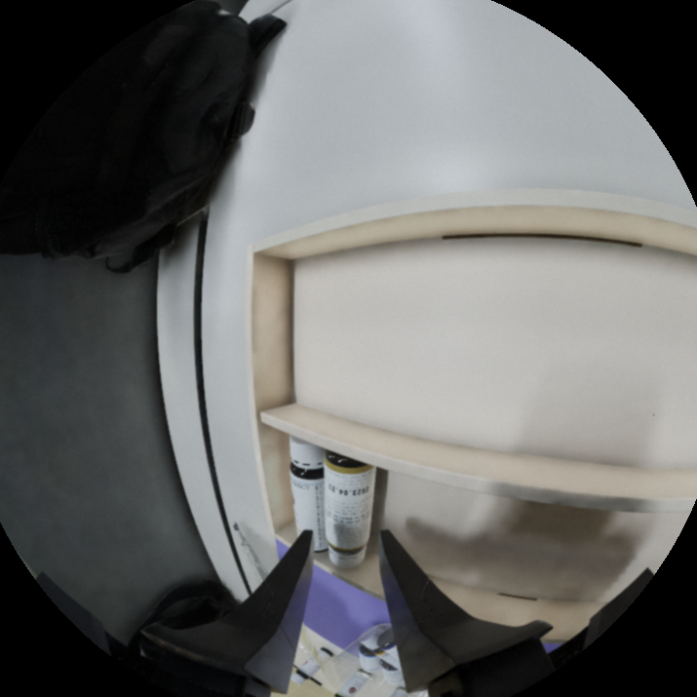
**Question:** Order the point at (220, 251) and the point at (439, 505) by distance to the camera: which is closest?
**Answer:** The point at (439, 505) is in front.

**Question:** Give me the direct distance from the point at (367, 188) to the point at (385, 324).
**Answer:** I get 2.6 inches.

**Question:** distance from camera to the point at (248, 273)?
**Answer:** The point at (248, 273) sits about 4.7 inches away.

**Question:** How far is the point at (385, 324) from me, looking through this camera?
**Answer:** Roughly 4.3 inches from the viewpoint.

